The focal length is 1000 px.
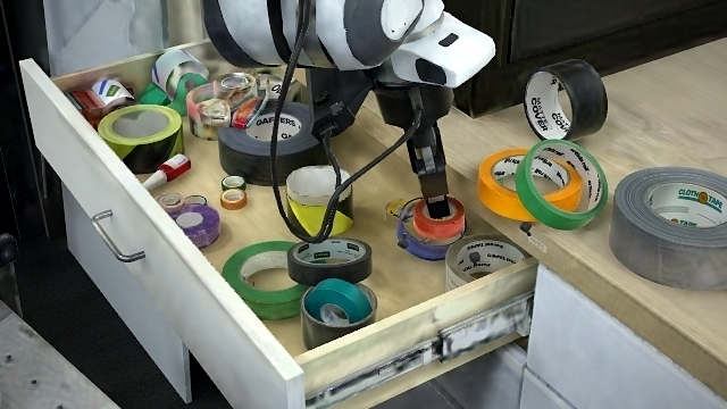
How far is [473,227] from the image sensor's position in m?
1.262

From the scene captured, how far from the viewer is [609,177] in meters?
1.074

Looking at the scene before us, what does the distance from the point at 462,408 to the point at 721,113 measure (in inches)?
18.68

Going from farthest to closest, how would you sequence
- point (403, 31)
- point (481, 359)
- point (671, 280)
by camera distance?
1. point (481, 359)
2. point (671, 280)
3. point (403, 31)

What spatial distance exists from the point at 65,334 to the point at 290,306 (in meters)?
1.241

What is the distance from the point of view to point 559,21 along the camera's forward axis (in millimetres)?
1176

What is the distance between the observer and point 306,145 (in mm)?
1335

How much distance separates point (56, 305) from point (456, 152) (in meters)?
1.439

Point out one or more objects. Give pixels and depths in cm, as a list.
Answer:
- green tape (586, 173): 101.6 cm
- small orange tape (226, 193): 130.8 cm
- red tape (420, 209): 104.7 cm
- black tape roll (590, 86): 108.7 cm

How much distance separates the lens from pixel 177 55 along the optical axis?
1.480 metres

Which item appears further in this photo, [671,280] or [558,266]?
[558,266]

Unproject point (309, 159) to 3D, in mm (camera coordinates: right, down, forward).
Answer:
(-72, -60, 1339)

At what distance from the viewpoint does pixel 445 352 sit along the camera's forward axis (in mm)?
1035

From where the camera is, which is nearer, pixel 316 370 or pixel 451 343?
pixel 316 370

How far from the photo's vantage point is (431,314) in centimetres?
100.7

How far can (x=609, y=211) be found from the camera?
3.341 ft

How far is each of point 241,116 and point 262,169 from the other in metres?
0.101

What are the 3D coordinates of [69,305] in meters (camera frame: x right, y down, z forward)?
(-0.668, 0.229, 2.277)
